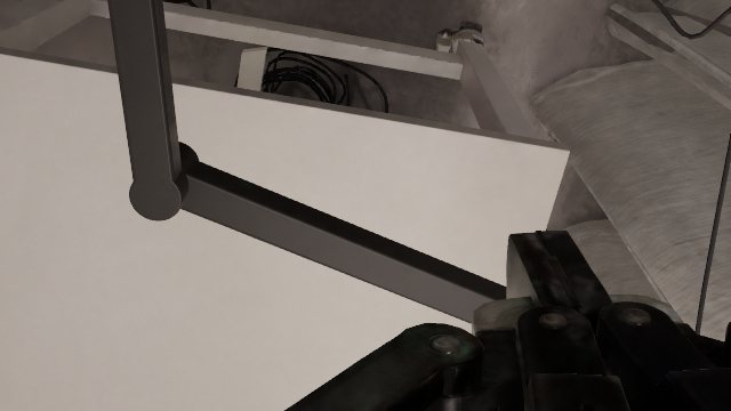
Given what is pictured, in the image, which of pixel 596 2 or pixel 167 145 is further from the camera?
pixel 596 2

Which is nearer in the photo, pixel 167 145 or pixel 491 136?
pixel 167 145

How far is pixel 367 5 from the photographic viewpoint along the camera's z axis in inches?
60.40

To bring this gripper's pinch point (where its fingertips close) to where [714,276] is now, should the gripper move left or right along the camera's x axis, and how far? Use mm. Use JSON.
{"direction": "right", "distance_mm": 349}

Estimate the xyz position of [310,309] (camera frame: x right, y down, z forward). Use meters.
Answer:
(-0.070, 0.132, 0.968)

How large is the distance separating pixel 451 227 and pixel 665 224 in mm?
284

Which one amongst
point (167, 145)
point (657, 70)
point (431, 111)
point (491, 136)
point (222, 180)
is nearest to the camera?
point (167, 145)

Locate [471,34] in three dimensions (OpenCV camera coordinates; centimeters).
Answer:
(20.5, -33.2, 149.5)

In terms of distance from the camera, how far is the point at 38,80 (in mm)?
842

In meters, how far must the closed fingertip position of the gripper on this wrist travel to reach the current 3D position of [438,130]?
0.706

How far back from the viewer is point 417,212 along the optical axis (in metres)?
0.912

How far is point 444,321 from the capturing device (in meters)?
0.976

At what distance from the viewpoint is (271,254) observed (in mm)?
934

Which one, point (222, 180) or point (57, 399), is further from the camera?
point (57, 399)

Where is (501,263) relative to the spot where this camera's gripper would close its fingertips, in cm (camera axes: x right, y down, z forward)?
(13.0, 5.5, 77.0)

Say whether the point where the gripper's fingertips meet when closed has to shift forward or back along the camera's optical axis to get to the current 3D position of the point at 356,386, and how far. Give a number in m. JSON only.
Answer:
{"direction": "back", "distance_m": 0.061}

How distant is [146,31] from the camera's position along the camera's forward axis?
0.368 m

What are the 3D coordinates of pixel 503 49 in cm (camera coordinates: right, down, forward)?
(28.2, -31.9, 157.3)

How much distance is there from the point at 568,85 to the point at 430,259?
114.9 cm

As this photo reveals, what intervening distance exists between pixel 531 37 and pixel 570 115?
0.246 meters

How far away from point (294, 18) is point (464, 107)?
1.309ft

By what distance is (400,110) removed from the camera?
5.335 ft

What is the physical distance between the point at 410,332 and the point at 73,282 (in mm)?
907

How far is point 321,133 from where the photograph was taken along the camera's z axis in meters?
0.869

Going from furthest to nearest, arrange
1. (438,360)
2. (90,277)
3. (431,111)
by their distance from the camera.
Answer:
(431,111)
(90,277)
(438,360)

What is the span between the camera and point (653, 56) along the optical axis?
1288 mm

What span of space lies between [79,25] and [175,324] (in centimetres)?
83.9
